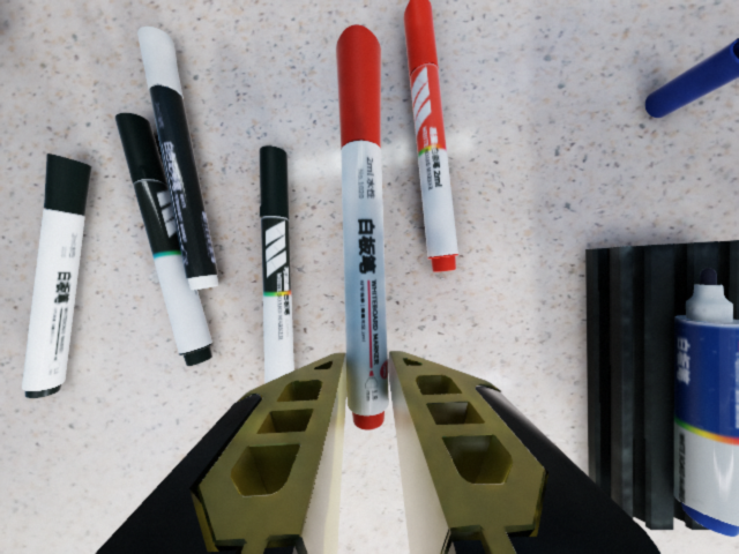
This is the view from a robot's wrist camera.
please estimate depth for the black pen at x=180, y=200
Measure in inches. approx. 4.9 in
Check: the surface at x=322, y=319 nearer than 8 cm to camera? no
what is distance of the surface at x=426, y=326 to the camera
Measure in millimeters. approx. 138 mm
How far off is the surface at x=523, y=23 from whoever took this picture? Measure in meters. approx. 0.128 m
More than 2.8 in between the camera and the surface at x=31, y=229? yes
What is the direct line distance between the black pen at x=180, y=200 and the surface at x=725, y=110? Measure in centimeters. approx. 30.6 cm
